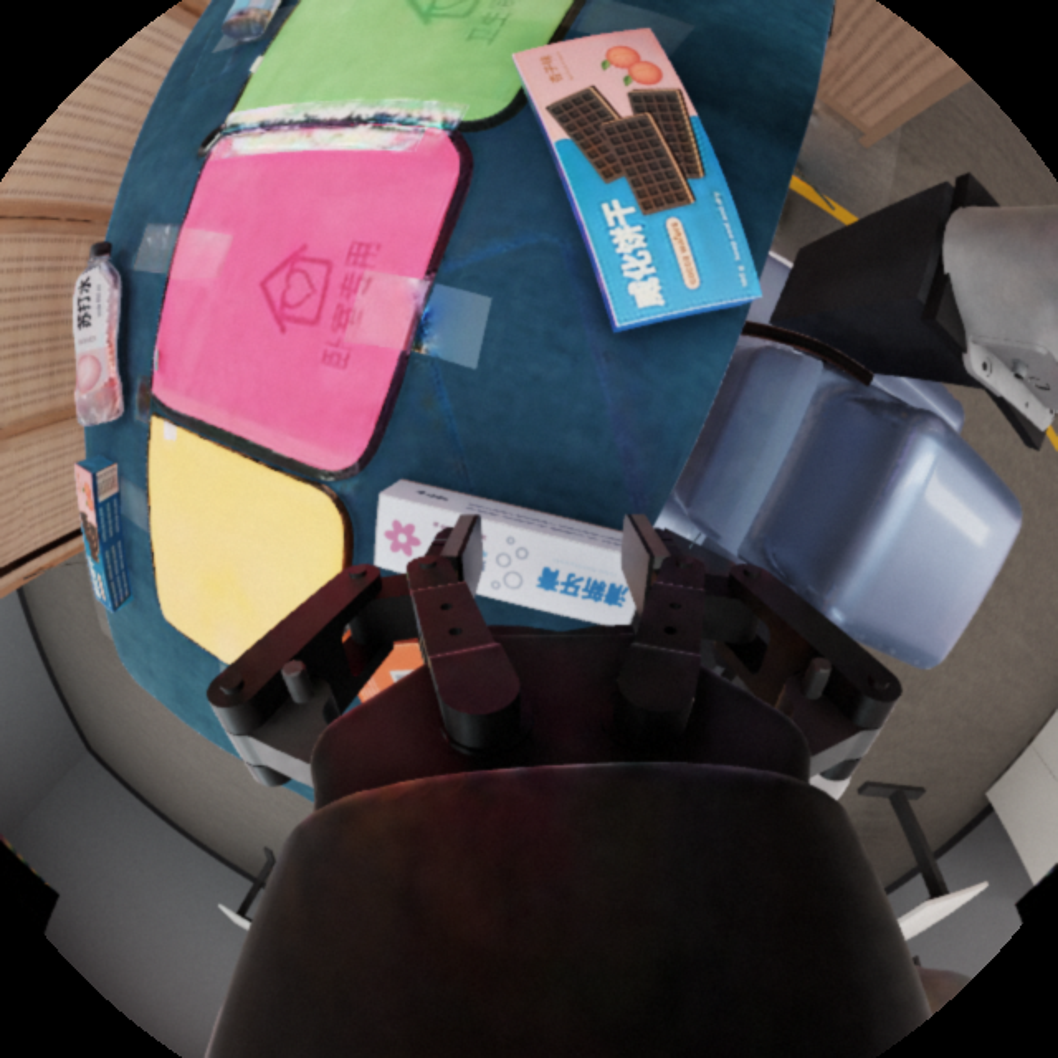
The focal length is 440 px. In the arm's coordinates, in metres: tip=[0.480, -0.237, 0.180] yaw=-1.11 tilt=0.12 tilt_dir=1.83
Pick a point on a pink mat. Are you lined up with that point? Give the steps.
Pink mat: pixel (280, 281)
Where the gripper would land: (572, 455)
Offset right in the picture ≈ -0.233 m
Offset up in the picture ≈ 0.150 m
Picture right, in the arm's axes = (cos(yaw), sin(yaw)) = (cos(-1.11), sin(-1.11)) = (0.445, -0.896)
Picture up, in the arm's axes = (-sin(yaw), cos(yaw)) = (0.896, 0.445)
Move = offset right × picture right + offset up × picture up = -0.233 × (0.445, -0.896) + 0.150 × (0.896, 0.445) = (0.031, 0.276) m
New position = tip + move = (0.480, -0.237) + (0.031, 0.276) = (0.511, 0.039) m
Distance to move = √(0.031² + 0.276²) = 0.278 m
Lined up (within 0.02 m)? 0.278 ≥ 0.02, so no
